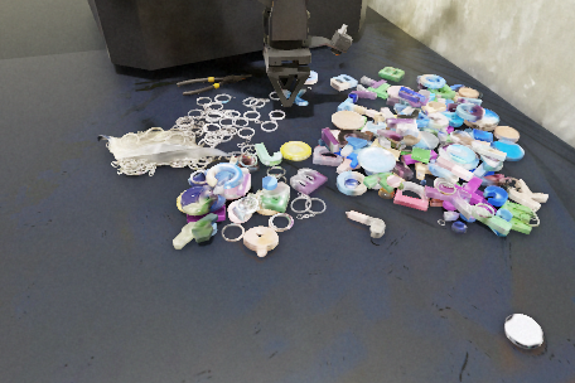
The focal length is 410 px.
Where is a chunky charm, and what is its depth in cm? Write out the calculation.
Position in the image: (278, 202)
Endpoints: (257, 192), (288, 198)
Apparent span = √((288 − 257)² + (198 − 192)²) = 32 px
Actual span ≈ 4.3 cm
Depth = focal length × actual span ÷ apparent span = 410 × 4.3 ÷ 32 = 55.1 cm
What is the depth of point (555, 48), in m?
0.68
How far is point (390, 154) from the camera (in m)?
0.61
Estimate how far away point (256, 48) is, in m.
0.87
